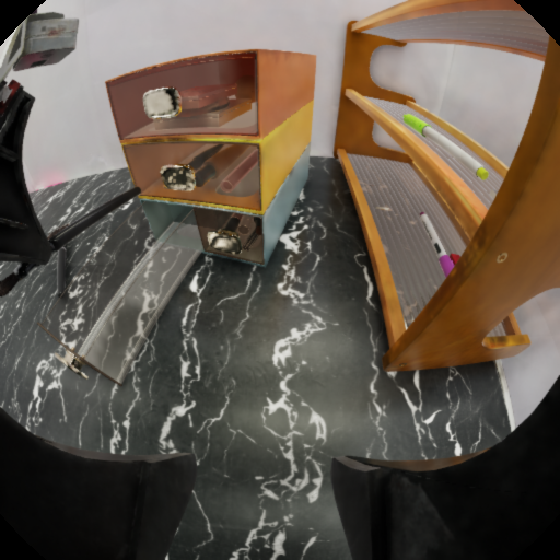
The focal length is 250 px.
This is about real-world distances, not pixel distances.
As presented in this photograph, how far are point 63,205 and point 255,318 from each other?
54.8cm

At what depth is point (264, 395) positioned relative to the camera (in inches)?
7.81

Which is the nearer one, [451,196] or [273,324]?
[451,196]

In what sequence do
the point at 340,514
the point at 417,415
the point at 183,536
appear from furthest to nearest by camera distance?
the point at 417,415 > the point at 183,536 > the point at 340,514

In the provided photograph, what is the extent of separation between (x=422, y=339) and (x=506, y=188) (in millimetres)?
118

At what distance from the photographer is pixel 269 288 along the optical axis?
0.890ft

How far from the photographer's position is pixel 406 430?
17.3 cm

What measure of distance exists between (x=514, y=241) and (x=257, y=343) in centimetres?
21.3

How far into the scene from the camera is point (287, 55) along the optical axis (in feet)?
0.536

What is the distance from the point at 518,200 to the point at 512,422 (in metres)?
0.285

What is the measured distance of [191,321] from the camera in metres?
0.243

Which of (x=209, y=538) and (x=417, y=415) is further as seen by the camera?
(x=417, y=415)

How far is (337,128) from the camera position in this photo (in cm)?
44.2

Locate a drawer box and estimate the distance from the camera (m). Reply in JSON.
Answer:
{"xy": [189, 171], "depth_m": 0.198}

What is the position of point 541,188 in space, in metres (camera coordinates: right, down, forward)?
(0.108, -0.038, 0.058)

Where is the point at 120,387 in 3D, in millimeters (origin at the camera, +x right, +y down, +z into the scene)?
(-152, 103, 192)

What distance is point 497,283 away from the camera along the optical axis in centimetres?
10.5

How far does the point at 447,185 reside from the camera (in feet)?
0.414
